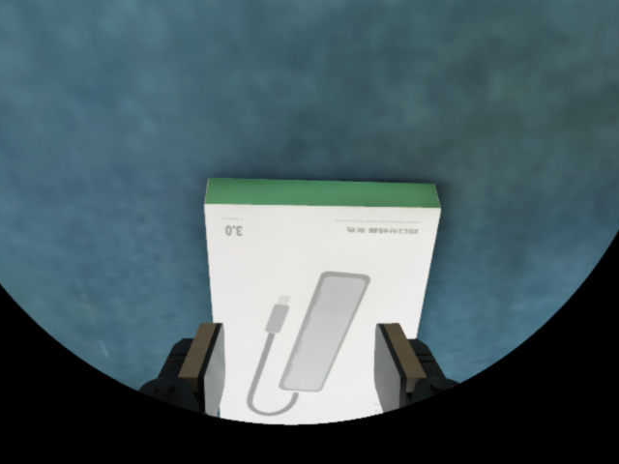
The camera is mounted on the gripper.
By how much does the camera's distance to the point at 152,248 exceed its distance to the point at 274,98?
44 mm.

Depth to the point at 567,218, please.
287 mm.

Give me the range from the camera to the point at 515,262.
302 mm.

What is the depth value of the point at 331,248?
269 mm.

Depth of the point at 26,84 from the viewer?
243 mm.

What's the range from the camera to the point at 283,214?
257 mm.

